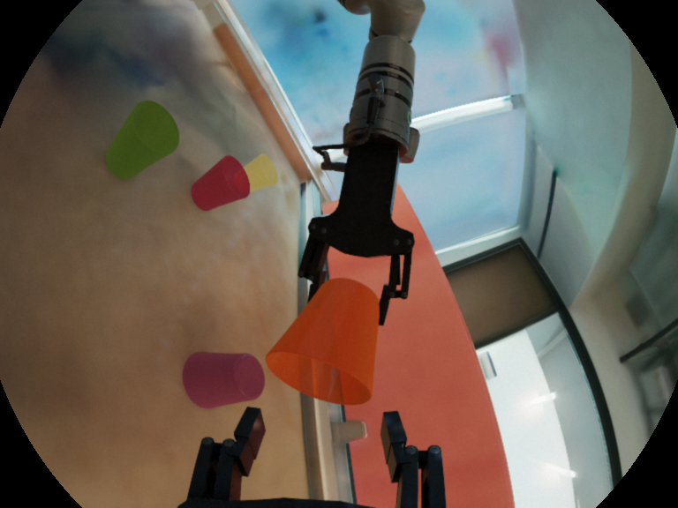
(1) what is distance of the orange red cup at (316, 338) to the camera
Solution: Approx. 14.0 cm
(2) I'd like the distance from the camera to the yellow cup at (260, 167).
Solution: Approx. 46.6 cm
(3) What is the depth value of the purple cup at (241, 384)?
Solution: Approx. 22.1 cm
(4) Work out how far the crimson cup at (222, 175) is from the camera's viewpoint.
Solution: Approx. 32.0 cm
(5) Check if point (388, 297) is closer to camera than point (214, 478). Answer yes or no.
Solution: No
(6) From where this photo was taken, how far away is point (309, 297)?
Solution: Approx. 20.9 cm
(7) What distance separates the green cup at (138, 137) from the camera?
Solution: Approx. 17.1 cm
